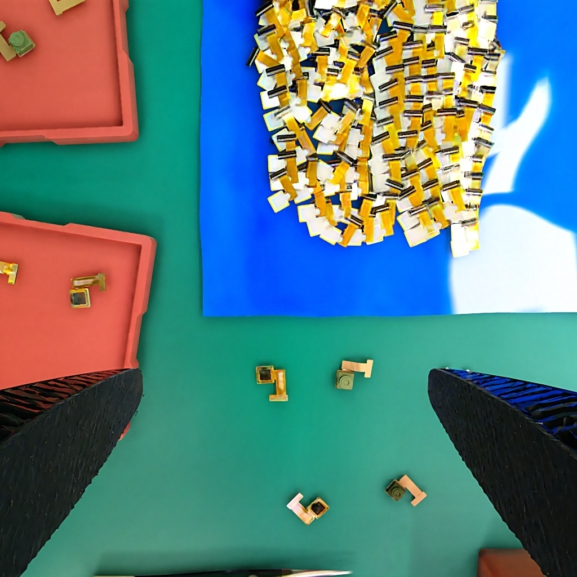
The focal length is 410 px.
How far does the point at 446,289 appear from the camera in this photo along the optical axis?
0.210 metres

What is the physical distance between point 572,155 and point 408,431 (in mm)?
164

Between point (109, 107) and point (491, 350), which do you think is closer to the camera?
point (109, 107)

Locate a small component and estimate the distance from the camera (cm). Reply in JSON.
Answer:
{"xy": [18, 45], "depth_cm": 18.3}

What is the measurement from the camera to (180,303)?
0.204 m

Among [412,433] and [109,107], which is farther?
[412,433]

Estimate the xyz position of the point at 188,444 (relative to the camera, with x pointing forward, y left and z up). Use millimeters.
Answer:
(208, 50, -79)

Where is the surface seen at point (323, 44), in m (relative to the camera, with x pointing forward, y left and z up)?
(0.198, -0.017, 0.117)

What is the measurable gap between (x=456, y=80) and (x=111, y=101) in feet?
0.543

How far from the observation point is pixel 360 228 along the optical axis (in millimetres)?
203

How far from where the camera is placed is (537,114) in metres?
0.209

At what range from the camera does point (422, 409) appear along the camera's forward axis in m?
0.214

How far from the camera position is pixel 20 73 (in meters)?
0.189

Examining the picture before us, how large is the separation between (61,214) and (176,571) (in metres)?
0.188

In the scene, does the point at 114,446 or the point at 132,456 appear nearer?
the point at 114,446

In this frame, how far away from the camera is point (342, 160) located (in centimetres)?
19.9

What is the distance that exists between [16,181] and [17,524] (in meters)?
0.172

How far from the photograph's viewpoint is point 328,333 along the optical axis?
209 mm
